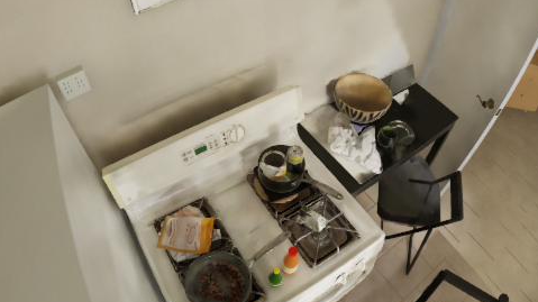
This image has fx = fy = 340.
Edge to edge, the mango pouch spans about 0.4 feet.
